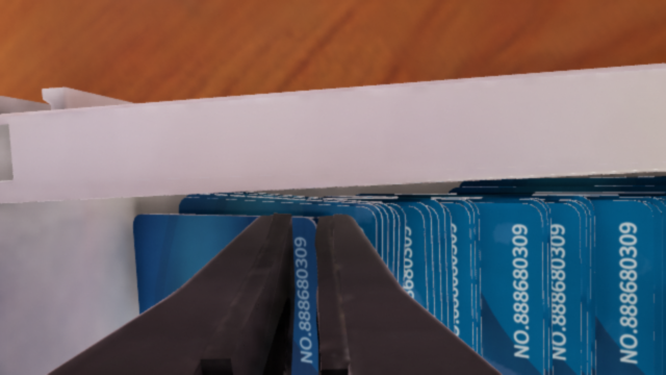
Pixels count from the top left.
depth at pixel (438, 61):
13.1 cm
pixel (36, 161) depth from viewpoint:
6.1 cm
farther from viewpoint pixel (220, 64) vs pixel (599, 286):
pixel (220, 64)
depth reading for pixel (486, 338):
11.4 cm
pixel (199, 245) distance from lens:
12.8 cm
